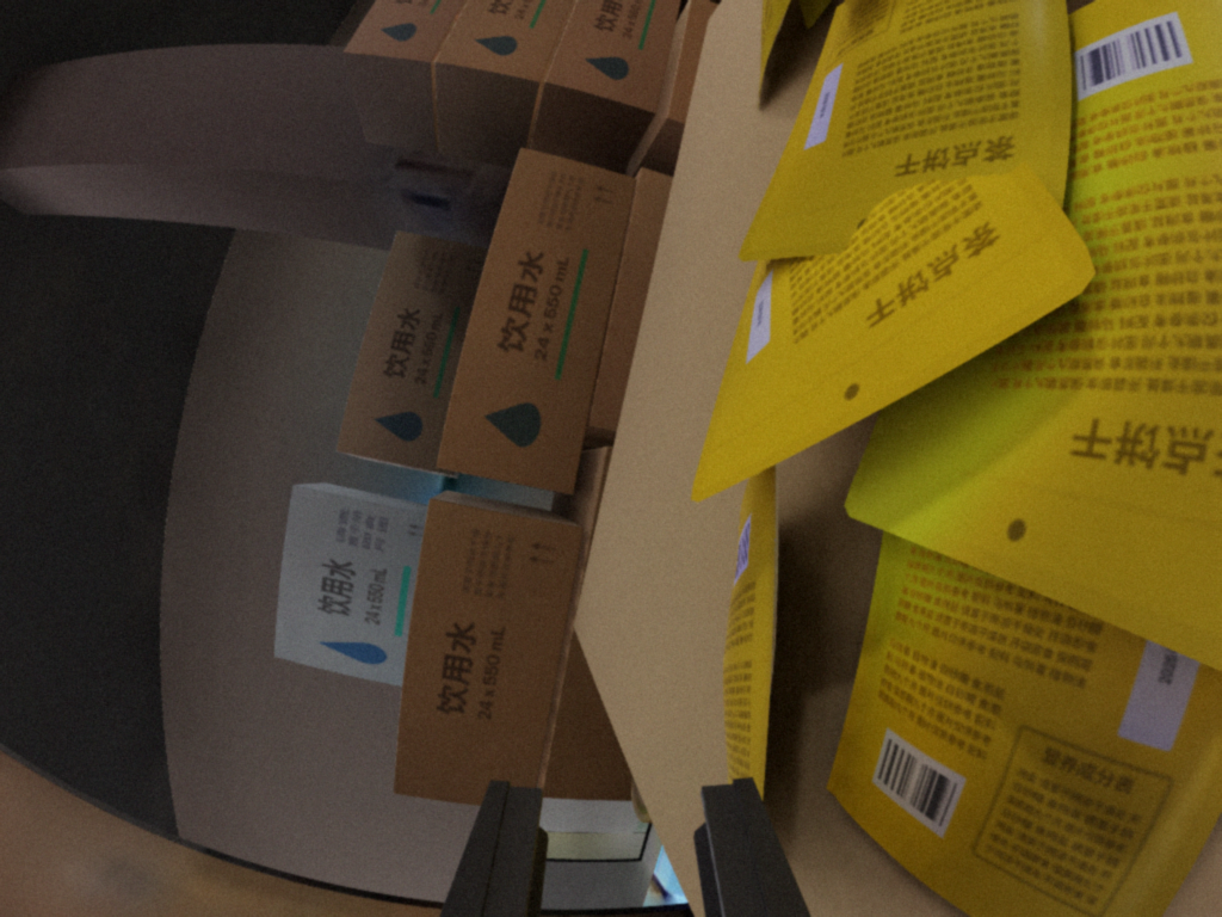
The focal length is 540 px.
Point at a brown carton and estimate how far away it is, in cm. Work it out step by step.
Position in the image: (544, 337)
Opposite edges: (472, 306), (604, 333)
Apparent size = √((604 - 472)² + (333 - 306)²) = 135 px
True size ≈ 21.3 cm
Distance = focal length × true size / apparent size = 540 × 21.3 / 135 = 85.2 cm
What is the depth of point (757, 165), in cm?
40.0
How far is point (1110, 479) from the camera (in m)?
0.077
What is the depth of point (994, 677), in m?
0.119
